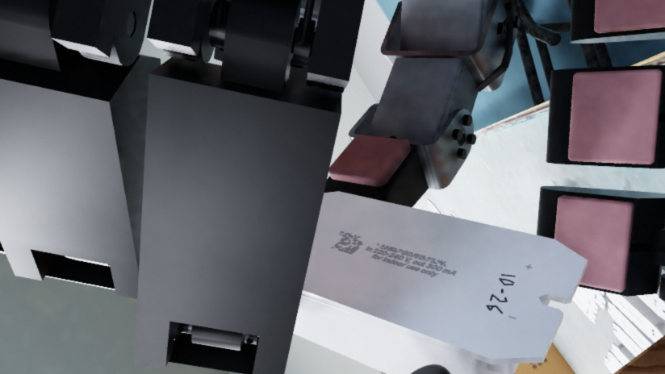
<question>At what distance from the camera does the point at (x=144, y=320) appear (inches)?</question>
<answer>About 3.9 inches from the camera.</answer>
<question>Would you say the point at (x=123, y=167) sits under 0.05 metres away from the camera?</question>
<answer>No.</answer>
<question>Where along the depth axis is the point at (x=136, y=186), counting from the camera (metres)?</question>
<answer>Roughly 0.104 metres.</answer>
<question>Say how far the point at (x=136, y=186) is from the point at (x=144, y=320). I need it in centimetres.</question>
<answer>~2.5 centimetres</answer>
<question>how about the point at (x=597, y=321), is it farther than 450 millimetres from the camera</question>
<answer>Yes.</answer>
